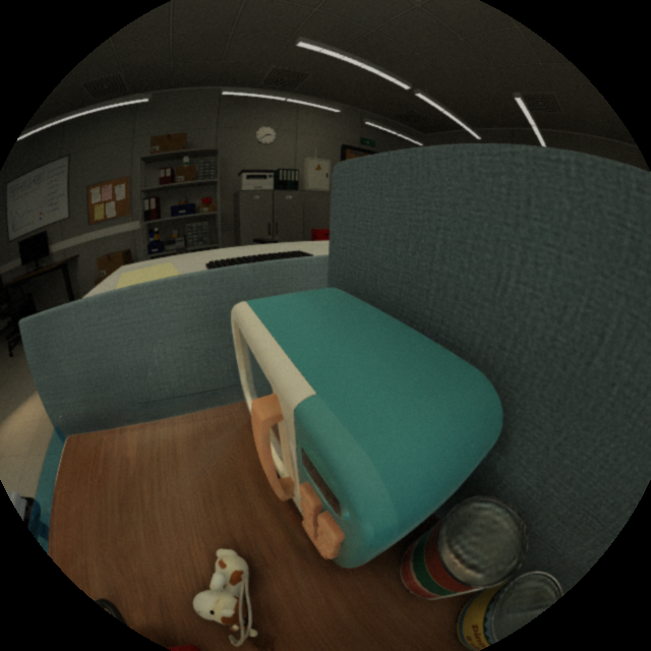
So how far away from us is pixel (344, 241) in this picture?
25.5 cm
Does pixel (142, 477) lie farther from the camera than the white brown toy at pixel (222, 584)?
Yes
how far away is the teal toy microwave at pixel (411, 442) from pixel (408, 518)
3.1 cm
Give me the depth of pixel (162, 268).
73.8 cm
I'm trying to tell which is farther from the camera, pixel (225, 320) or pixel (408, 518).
Pixel (225, 320)
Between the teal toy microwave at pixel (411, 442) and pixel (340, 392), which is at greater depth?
Pixel (340, 392)
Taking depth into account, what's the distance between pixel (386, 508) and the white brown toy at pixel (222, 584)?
14.4 cm
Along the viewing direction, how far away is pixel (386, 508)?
6.8 cm
